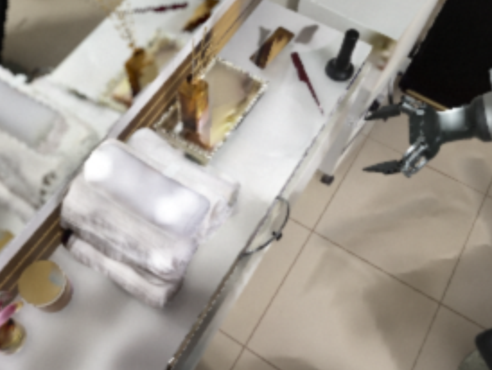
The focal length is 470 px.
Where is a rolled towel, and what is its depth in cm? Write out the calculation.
Location: (126, 225)
Endpoints: (64, 189), (186, 263)
Size in the image = √((186 - 64)² + (263 - 189)²) = 143 px
Physical size ≈ 23.6 cm
Distance = focal length × physical size / size in the image = 470 × 23.6 / 143 = 77.6 cm
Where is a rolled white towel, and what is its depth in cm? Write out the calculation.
Location: (131, 189)
Endpoints: (93, 153), (204, 217)
Size in the image = √((204 - 93)² + (217 - 153)²) = 128 px
Physical size ≈ 20.4 cm
Distance = focal length × physical size / size in the image = 470 × 20.4 / 128 = 74.9 cm
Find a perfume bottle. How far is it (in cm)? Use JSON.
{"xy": [2, 325], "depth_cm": 75.9}
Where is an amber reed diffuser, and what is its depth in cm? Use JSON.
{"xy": [196, 115], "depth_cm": 95.5}
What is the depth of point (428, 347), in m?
1.67
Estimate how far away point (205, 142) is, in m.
1.00
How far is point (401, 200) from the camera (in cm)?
194.2
